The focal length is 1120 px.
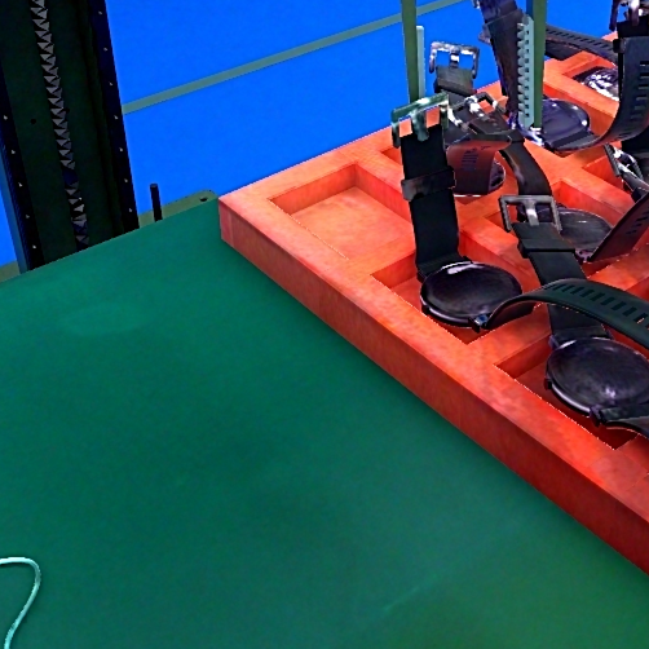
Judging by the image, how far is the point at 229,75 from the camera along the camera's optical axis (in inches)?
94.48

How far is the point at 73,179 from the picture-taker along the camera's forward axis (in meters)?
1.230

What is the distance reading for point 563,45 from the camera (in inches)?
26.41

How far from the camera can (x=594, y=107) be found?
24.20 inches

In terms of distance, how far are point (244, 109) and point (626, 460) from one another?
1.958 meters

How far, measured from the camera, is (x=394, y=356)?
1.552 feet

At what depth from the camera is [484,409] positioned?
435 millimetres

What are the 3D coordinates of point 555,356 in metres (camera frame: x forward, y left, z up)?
(0.450, -0.093, -0.013)

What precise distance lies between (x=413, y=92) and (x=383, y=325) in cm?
10.8

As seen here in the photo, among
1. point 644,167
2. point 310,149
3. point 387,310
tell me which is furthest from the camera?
point 310,149

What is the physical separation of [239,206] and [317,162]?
5.5cm

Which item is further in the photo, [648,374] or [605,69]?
[605,69]

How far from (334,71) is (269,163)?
0.400m

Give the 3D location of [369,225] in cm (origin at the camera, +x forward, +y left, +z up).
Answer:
(55.4, -2.2, 4.9)

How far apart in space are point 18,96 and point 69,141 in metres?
0.069

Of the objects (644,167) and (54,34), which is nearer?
(644,167)

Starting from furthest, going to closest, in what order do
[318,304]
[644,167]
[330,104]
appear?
1. [330,104]
2. [644,167]
3. [318,304]

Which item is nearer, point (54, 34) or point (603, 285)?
point (603, 285)

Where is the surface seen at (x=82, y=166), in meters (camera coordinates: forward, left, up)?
(1.267, 0.274, 0.179)

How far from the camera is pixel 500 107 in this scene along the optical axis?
566mm

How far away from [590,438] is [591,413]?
1.8cm

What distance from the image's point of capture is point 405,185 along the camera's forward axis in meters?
0.490

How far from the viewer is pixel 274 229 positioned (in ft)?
1.729
